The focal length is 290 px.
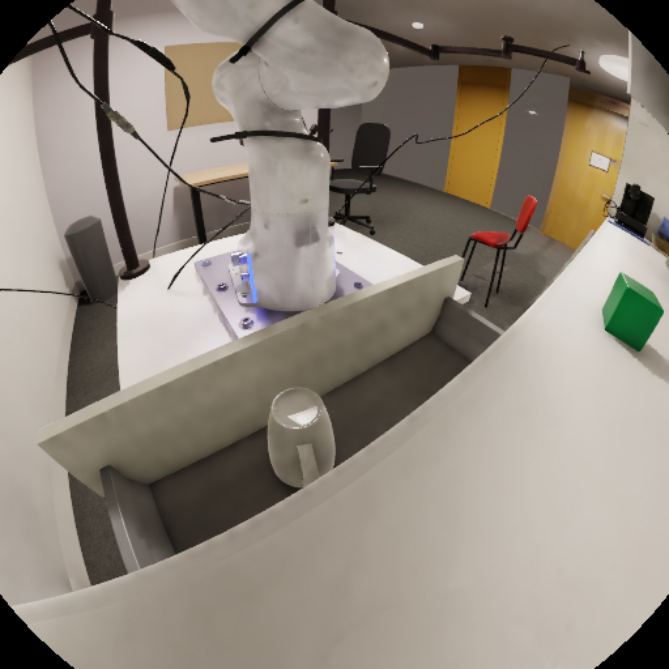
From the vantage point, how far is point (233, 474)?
11.26 inches

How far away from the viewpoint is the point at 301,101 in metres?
0.26

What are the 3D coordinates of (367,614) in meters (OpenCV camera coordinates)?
(0.011, 0.094, 0.065)

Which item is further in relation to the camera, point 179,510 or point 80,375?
point 80,375

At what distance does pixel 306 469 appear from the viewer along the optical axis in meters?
0.23

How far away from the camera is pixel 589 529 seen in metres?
0.07

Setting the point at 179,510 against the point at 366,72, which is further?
the point at 179,510

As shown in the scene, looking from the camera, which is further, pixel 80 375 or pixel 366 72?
pixel 80 375

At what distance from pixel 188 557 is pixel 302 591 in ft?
0.14

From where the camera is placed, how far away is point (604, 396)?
135 mm

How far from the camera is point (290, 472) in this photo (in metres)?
0.26

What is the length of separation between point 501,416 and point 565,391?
6.0 cm

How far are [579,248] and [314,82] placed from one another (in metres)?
1.44

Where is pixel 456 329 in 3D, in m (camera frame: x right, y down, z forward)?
(0.203, -0.008, 0.457)

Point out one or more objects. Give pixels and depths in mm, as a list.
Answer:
- white cup (297, 467): 249 mm

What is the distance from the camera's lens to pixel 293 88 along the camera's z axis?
234 mm

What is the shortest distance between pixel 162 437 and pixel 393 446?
0.24 m

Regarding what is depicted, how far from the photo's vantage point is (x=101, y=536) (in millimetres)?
641
